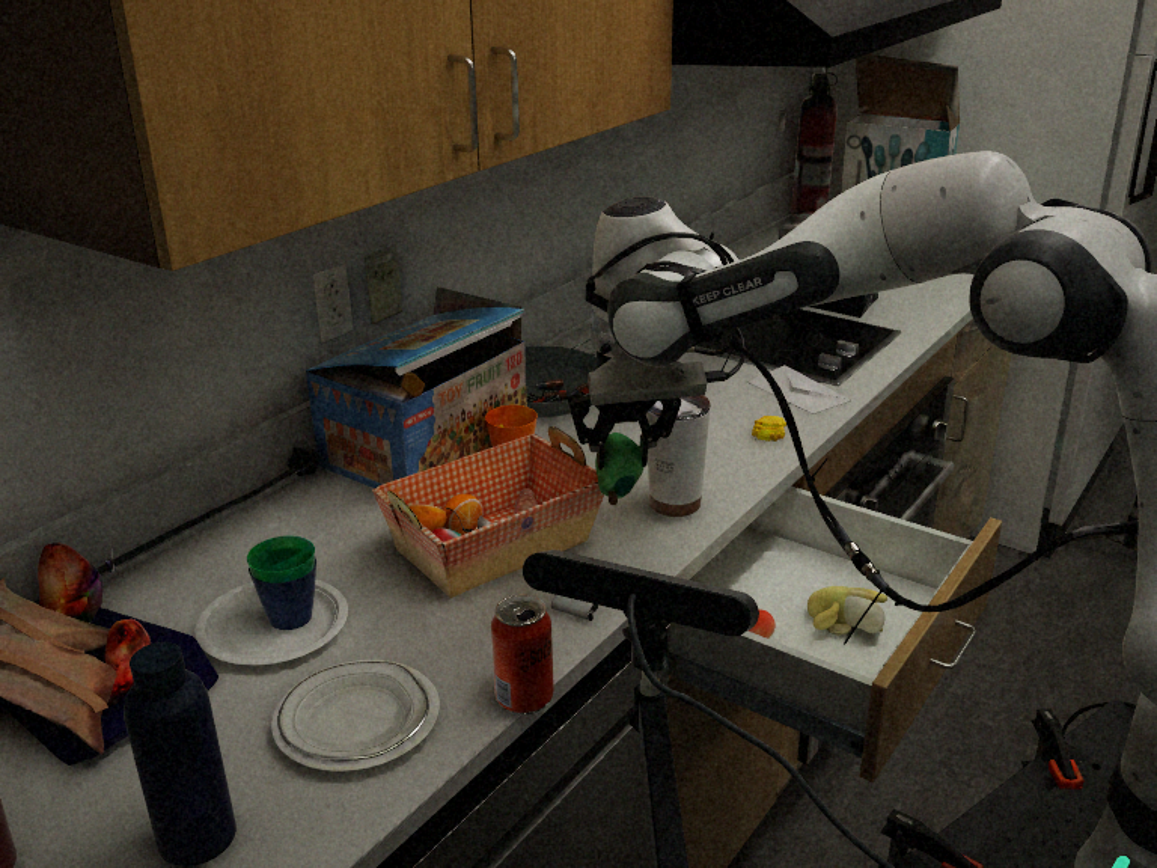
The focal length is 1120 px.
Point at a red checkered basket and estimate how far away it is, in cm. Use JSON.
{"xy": [553, 481], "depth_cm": 158.7}
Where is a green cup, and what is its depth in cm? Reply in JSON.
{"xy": [274, 559], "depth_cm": 139.2}
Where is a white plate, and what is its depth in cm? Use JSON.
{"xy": [226, 626], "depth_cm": 138.2}
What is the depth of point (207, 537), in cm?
156.9
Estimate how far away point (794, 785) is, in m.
2.315
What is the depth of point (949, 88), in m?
2.586
